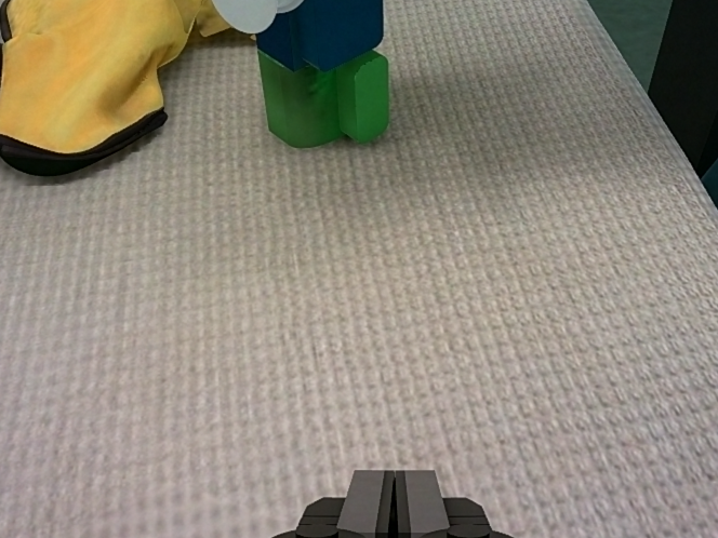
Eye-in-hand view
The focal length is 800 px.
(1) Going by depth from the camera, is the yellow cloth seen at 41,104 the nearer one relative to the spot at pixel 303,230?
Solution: No
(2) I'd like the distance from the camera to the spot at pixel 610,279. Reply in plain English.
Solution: About 451 millimetres from the camera.
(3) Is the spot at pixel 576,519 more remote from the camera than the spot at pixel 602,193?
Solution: No
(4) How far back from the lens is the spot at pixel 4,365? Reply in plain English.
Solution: Roughly 430 millimetres from the viewpoint.
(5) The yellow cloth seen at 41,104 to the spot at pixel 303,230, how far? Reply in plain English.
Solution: Roughly 232 millimetres in a straight line.
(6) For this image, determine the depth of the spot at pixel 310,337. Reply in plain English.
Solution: Around 435 millimetres.
